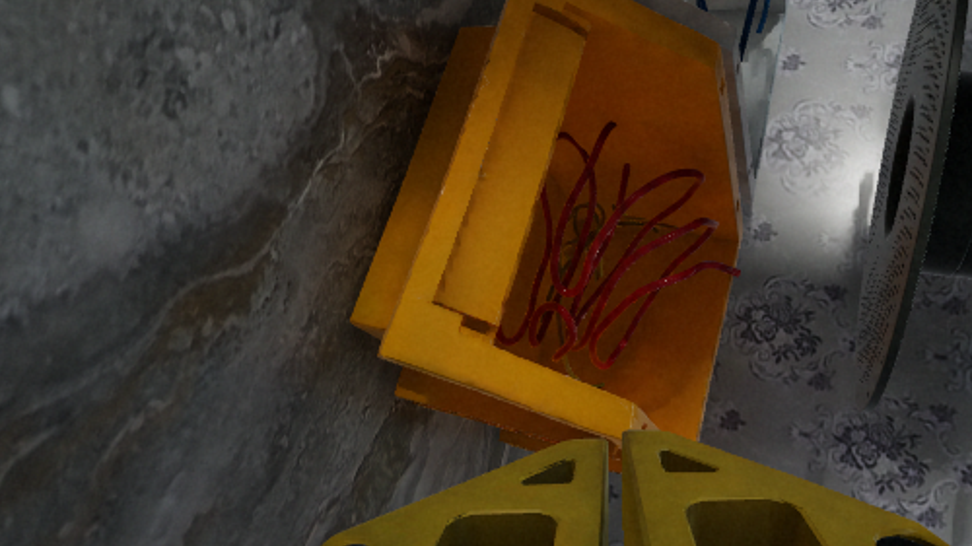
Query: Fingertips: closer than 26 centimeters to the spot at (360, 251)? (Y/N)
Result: Y
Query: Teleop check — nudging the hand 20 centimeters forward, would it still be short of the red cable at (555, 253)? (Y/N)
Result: N
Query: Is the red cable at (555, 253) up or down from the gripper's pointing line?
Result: It's down.
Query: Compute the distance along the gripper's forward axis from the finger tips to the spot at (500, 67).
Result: 12.5 centimeters in the pointing direction.
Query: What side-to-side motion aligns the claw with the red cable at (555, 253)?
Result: 1.5 centimeters to the left or so.
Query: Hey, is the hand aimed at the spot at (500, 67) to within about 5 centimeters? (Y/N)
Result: Y
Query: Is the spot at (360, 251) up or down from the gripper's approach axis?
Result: Move the gripper down.
